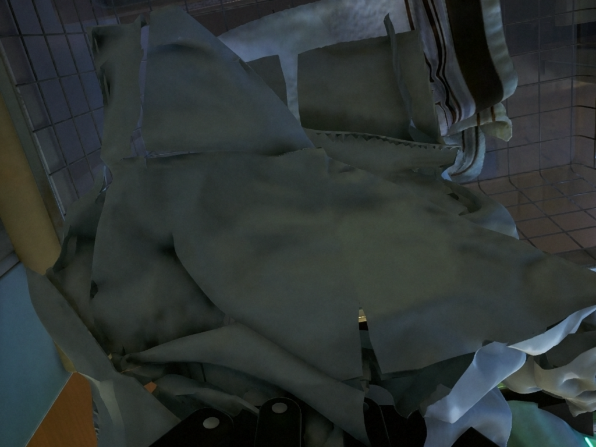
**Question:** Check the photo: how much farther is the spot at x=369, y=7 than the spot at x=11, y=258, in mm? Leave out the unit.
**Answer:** 94

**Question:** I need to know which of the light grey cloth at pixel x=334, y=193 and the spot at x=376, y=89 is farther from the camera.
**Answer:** spot at x=376, y=89

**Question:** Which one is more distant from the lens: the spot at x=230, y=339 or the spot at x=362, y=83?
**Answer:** spot at x=362, y=83

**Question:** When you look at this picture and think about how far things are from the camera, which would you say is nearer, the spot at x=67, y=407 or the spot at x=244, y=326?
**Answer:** spot at x=244, y=326

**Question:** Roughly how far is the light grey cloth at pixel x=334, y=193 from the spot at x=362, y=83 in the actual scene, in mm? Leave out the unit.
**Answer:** 135

